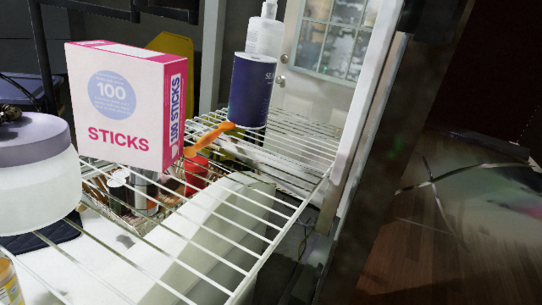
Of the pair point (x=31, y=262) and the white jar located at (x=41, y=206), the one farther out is point (x=31, y=262).
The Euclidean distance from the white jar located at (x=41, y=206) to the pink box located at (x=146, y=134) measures 13.8 cm.
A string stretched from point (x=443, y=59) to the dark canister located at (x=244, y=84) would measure 63.5 cm.
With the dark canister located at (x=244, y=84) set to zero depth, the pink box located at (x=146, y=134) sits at -18.1 cm.
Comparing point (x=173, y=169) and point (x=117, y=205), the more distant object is point (x=173, y=169).
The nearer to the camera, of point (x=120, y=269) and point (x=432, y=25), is point (x=120, y=269).
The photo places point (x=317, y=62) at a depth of 185.5 cm.
